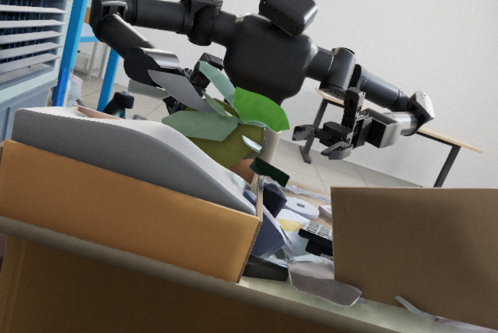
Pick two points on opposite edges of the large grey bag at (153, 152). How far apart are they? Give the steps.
Real size ~ 35.4 cm
Edge pixels: (16, 109), (246, 181)
Size in pixels = sqrt((246 - 16)**2 + (181 - 109)**2) = 241 px
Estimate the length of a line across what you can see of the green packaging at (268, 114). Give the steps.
Real size ~ 10.0 cm
Edge pixels: (232, 102), (288, 121)
Size in pixels = sqrt((288 - 232)**2 + (121 - 102)**2) = 59 px
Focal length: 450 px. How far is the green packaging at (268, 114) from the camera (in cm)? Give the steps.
Distance from the camera = focal length * real size / size in pixels = 450 * 10.0 / 59 = 76.3 cm
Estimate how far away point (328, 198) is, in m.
1.153
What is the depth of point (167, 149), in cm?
58.9
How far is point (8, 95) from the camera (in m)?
1.860
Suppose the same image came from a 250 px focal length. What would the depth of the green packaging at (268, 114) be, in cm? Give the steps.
Distance from the camera = focal length * real size / size in pixels = 250 * 10.0 / 59 = 42.4 cm
